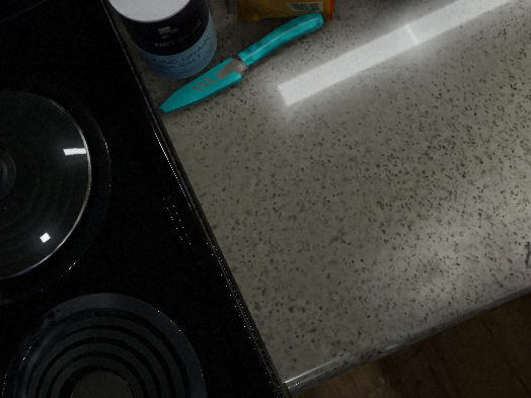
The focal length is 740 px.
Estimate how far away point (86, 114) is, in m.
0.73
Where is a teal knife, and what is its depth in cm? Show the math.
Position in the image: (195, 93)
Edges: (163, 113), (321, 16)
Apparent size = sqrt((321 - 163)**2 + (113 - 16)**2) = 185 px
True size ~ 19.0 cm
Distance = focal length * true size / apparent size = 740 * 19.0 / 185 = 76.0 cm
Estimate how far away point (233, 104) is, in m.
0.76
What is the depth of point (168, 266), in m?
0.68
